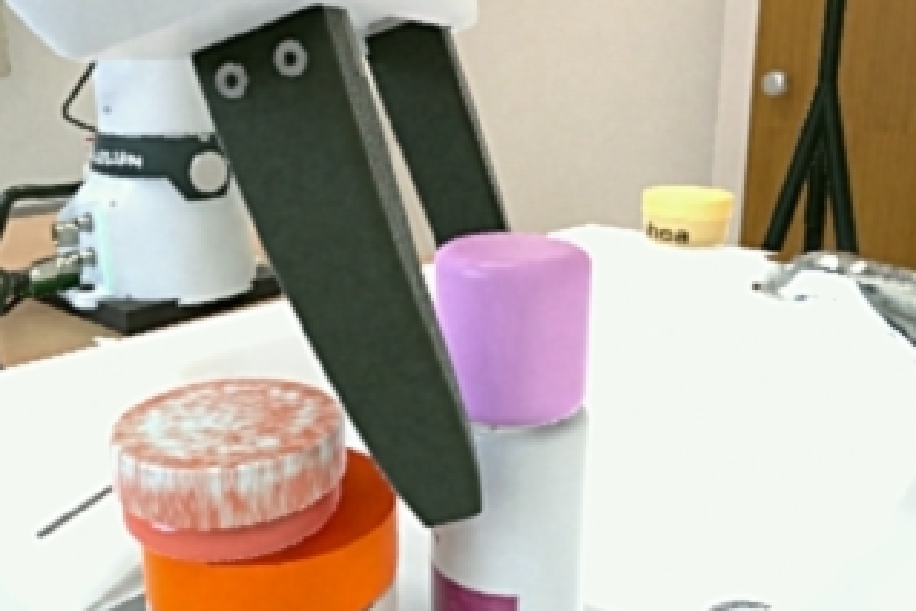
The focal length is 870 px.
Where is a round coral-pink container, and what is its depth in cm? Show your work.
Location: (225, 471)
Edges: (109, 470), (344, 470)
Apparent size = 344 - 109 = 235 px
Physical size ~ 4.7 cm
Distance from the camera = focal length * physical size / apparent size = 870 * 4.7 / 235 = 17.4 cm
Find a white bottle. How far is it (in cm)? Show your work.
Location: (535, 480)
Edges: (428, 552), (582, 559)
Apparent size = sqrt((582 - 428)**2 + (559 - 552)**2) = 154 px
Physical size ~ 3.7 cm
Distance from the camera = focal length * physical size / apparent size = 870 * 3.7 / 154 = 20.9 cm
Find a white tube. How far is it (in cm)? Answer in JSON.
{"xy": [110, 586], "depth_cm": 22.9}
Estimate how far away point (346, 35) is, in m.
0.14
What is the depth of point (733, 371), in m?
0.65
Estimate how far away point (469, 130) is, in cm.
24.7
